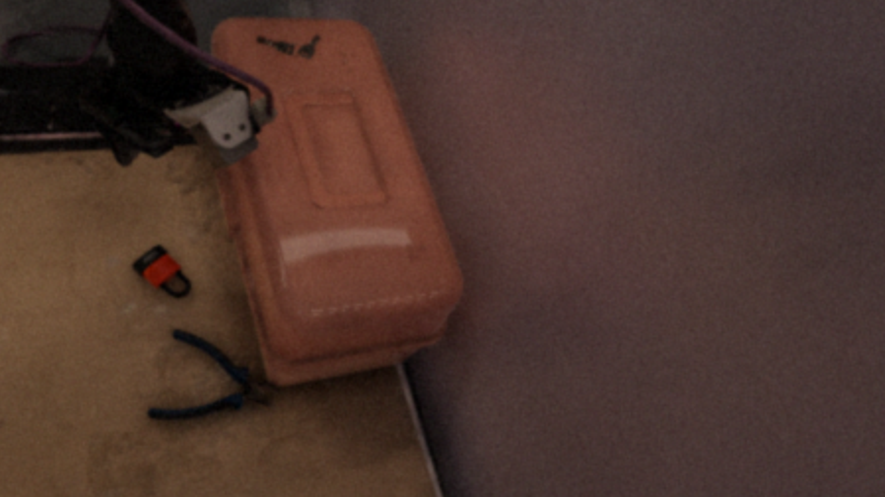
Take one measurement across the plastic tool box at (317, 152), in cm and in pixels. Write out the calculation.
True span: about 43.6 cm
Edge pixels: (281, 18), (375, 368)
Span in the image = sqrt((375 - 281)^2 + (368 - 18)^2) = 362 px
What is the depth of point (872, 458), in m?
0.299
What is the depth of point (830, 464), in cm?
31.9
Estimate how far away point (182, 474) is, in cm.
66.3
